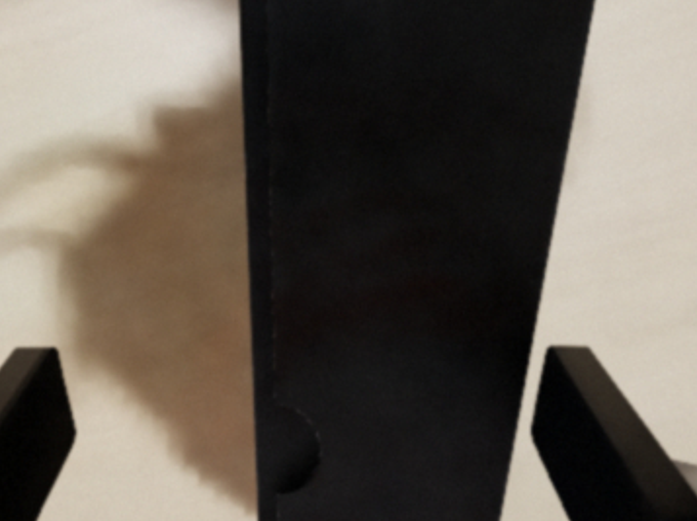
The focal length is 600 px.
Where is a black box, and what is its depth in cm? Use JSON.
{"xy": [381, 170], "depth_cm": 9.4}
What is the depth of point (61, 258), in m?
0.265
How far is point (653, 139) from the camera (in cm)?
23.6
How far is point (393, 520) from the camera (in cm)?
12.5
